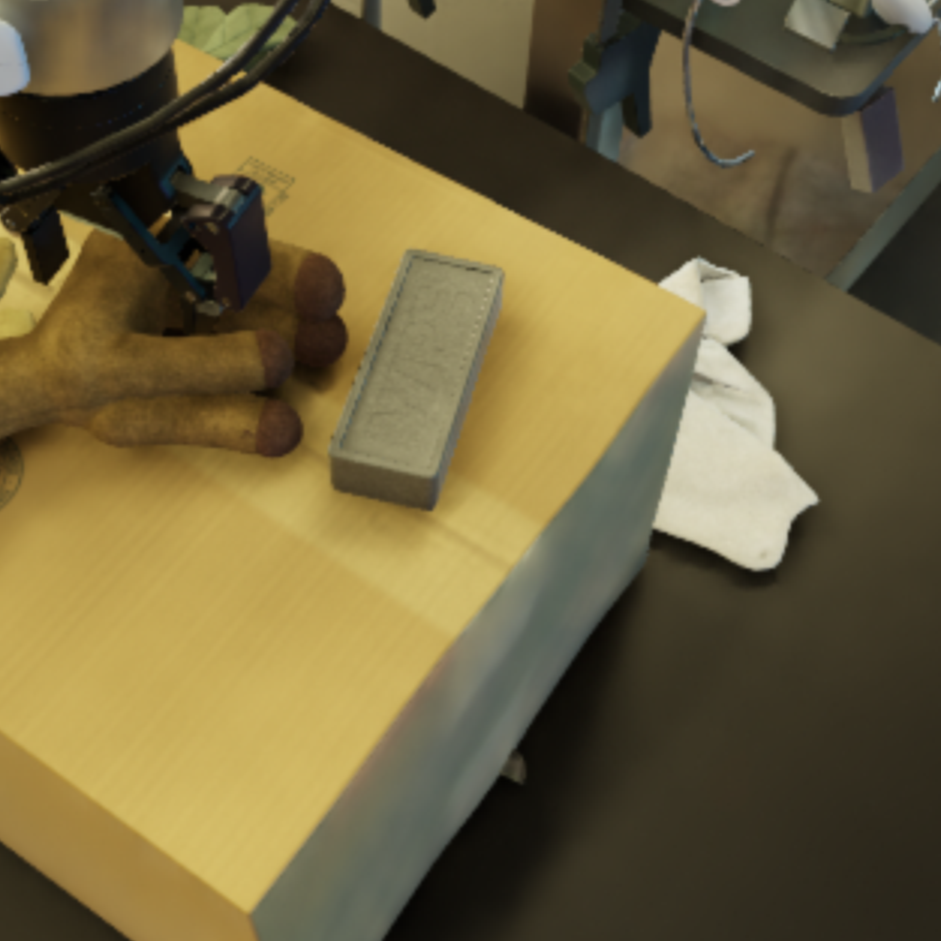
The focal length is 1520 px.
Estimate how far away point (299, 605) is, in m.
0.649
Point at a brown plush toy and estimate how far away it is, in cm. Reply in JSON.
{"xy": [142, 383], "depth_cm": 66.3}
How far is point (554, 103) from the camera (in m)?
1.414
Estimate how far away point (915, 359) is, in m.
1.071
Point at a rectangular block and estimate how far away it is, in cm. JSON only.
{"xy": [428, 392], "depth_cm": 68.3}
